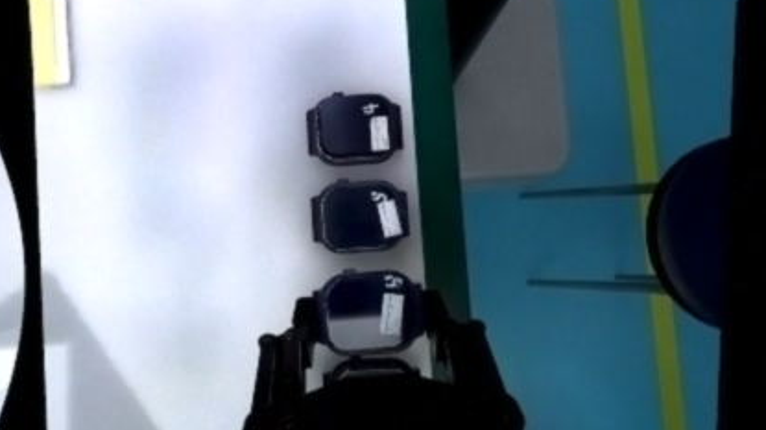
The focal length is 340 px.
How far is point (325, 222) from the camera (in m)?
0.195
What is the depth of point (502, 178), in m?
0.711
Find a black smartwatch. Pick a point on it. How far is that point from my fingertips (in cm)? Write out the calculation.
Where the fingertips would meet: at (368, 305), depth ≈ 17.9 cm
Black smartwatch: at (368, 323), depth ≈ 17.0 cm
Forward = object depth − fingertip depth = 17.0 − 17.9 = -0.9 cm
Right of the fingertips ≈ 0.0 cm
Down from the fingertips ≈ 0.8 cm
Total distance = √(forward² + right² + down²) = √((-0.9)² + 0.0² + 0.8²) = 1.2 cm
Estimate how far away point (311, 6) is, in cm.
21.6
